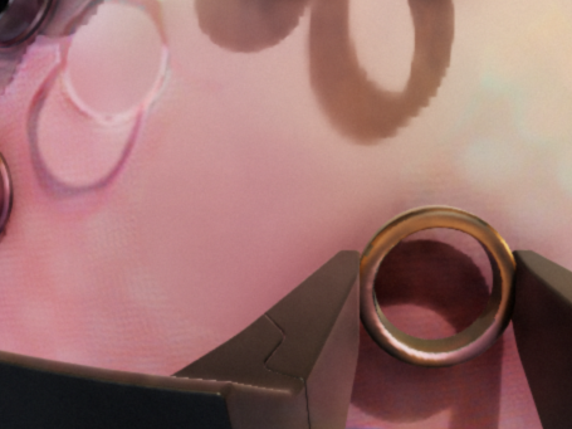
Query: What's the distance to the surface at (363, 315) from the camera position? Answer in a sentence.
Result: Seen from the camera, the surface at (363, 315) lies at a depth of 10.3 cm.
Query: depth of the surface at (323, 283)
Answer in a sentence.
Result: In camera coordinates, the surface at (323, 283) has a depth of 8.8 cm.
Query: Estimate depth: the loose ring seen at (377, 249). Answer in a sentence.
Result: Measured from the camera, the loose ring seen at (377, 249) is 10.1 cm away.
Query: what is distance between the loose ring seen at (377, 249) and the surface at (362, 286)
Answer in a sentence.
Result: Taking depth into account, the loose ring seen at (377, 249) and the surface at (362, 286) are 0.8 cm apart.
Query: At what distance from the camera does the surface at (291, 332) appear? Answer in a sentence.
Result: The surface at (291, 332) has a depth from the camera of 7.1 cm.
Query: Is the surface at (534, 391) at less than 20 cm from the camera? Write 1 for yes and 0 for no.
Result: 1
